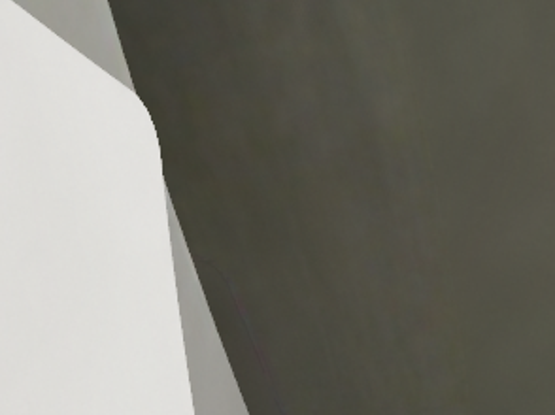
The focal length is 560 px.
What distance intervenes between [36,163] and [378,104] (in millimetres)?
537

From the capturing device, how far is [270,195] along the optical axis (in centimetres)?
73.8

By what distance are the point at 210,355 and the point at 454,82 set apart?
16.86 inches

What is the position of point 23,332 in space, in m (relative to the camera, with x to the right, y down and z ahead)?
(-0.083, 0.041, 0.168)

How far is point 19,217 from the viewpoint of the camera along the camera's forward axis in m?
0.18

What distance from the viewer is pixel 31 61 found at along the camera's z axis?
20.0 centimetres

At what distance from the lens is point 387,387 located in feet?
2.77

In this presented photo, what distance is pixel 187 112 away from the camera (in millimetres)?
706

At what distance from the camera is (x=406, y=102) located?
0.67 m

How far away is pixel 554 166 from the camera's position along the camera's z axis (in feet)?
2.23

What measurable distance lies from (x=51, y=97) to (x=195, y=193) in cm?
53.7

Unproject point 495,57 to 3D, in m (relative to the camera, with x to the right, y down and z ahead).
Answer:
(0.264, -0.182, 0.635)

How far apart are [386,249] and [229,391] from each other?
11.20 inches

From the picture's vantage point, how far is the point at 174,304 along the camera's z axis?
295 millimetres

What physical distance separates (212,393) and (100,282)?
0.38 metres

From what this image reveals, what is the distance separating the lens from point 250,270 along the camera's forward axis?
786 mm

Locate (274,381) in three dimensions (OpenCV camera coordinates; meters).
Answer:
(-0.004, 0.275, 0.862)
